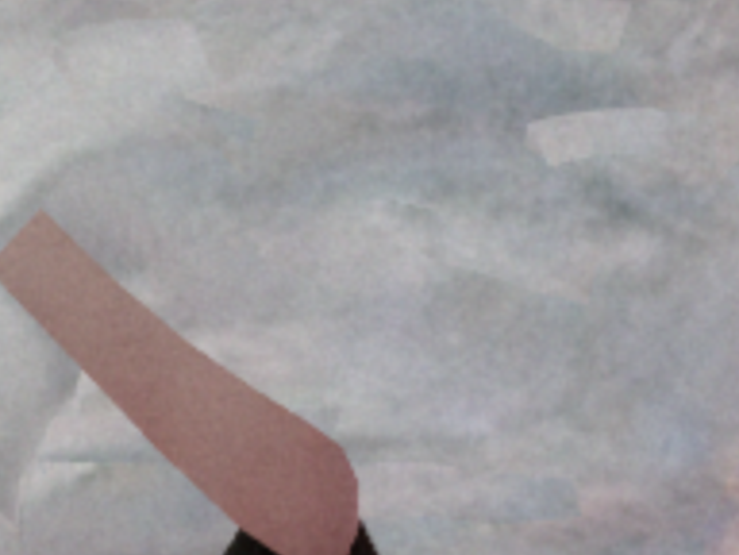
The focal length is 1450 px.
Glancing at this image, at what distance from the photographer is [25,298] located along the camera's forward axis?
7.8 centimetres

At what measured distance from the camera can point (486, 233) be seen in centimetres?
13.4

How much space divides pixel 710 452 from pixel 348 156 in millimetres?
46

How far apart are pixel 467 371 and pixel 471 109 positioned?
0.089ft

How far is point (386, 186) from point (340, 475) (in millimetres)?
44

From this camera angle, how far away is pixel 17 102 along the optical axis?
139 millimetres

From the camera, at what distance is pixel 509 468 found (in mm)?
140

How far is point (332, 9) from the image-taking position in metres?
0.141

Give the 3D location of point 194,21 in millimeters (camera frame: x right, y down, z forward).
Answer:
(-17, -25, 140)

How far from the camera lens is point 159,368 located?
8.5cm

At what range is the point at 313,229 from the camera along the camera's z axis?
0.438 ft

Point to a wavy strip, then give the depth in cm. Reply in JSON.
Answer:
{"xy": [202, 406], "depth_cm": 8.6}

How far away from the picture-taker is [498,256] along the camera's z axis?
135 millimetres

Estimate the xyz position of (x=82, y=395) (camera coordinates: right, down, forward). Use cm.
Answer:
(-2.5, 1.0, 12.7)

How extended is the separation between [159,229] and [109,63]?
17mm
